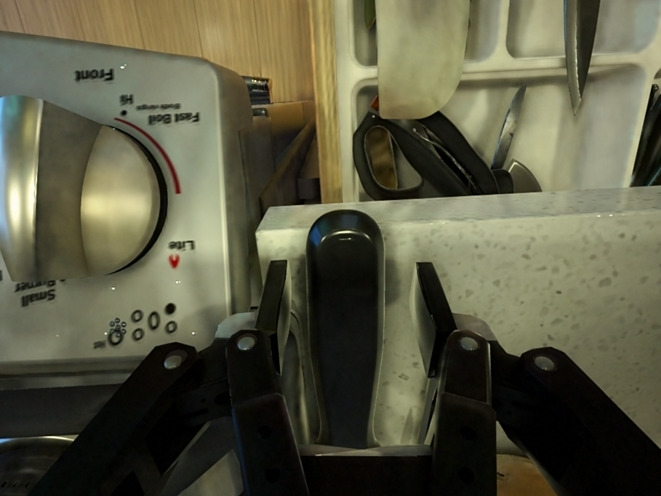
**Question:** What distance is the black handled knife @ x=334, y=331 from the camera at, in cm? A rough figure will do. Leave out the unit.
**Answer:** 15

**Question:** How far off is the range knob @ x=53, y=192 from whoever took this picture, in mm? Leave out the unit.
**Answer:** 111

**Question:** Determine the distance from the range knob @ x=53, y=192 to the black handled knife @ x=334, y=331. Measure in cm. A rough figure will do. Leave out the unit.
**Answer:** 10

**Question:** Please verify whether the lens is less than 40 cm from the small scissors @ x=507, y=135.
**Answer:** Yes.

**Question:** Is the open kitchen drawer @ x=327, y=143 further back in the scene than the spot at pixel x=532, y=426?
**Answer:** Yes.

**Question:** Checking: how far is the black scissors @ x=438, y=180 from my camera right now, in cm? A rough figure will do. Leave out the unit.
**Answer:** 26

